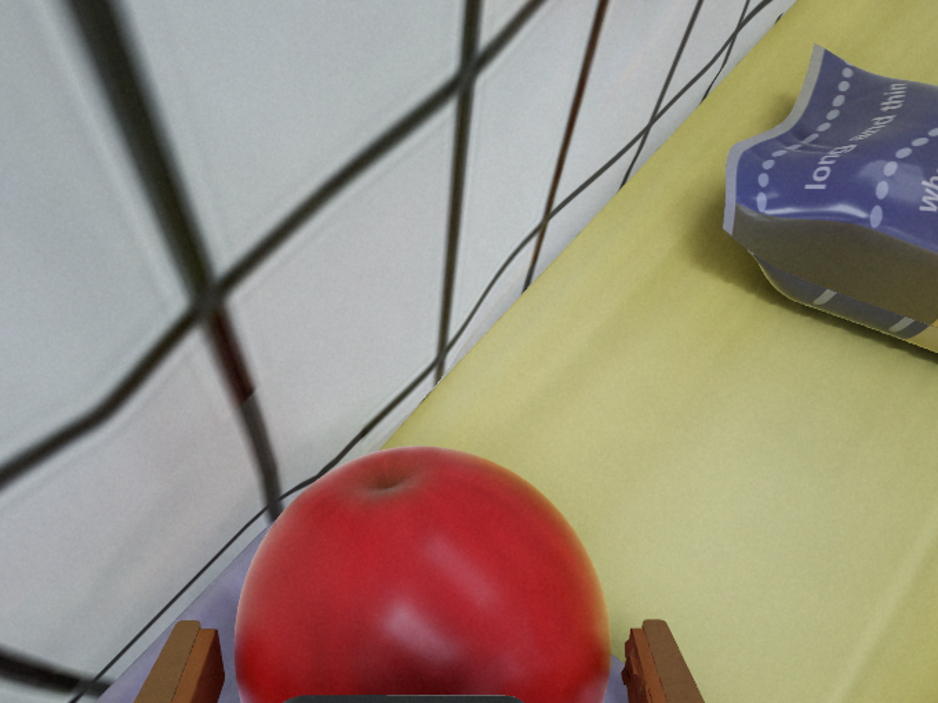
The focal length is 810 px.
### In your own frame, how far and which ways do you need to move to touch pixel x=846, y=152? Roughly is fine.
11 centimetres right, then 7 centimetres up, then 11 centimetres forward

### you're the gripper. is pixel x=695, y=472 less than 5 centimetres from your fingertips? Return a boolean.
False

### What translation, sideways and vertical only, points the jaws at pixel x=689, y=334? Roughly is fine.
8 centimetres right, then 2 centimetres up

